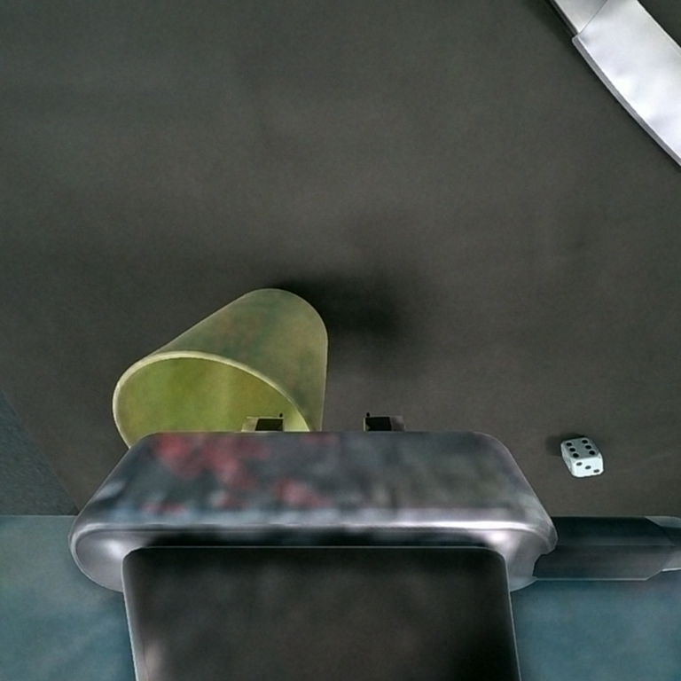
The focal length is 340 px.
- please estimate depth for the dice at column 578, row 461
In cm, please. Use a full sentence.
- The dice at column 578, row 461 has a depth from the camera of 19.3 centimeters.
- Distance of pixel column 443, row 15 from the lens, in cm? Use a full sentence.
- In camera coordinates, pixel column 443, row 15 has a depth of 11.8 centimeters.
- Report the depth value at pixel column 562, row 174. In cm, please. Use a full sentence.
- The distance from the camera to pixel column 562, row 174 comes out to 13.8 centimeters.
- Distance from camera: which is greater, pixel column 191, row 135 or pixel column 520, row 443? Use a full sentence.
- Of pixel column 191, row 135 and pixel column 520, row 443, the more distant from the viewpoint is pixel column 520, row 443.
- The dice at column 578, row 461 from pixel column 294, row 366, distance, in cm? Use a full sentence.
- Measured in 3D, the distance from the dice at column 578, row 461 to pixel column 294, row 366 is 18.0 centimeters.
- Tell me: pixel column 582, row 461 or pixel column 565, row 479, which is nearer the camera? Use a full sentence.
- Out of pixel column 582, row 461 and pixel column 565, row 479, closest to the camera is pixel column 582, row 461.
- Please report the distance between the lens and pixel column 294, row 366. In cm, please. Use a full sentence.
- In this image, the depth of pixel column 294, row 366 is roughly 11.8 centimeters.
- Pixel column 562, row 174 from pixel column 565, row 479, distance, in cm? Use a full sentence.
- In the real scene, pixel column 562, row 174 and pixel column 565, row 479 are separated by 19.1 centimeters, point to point.
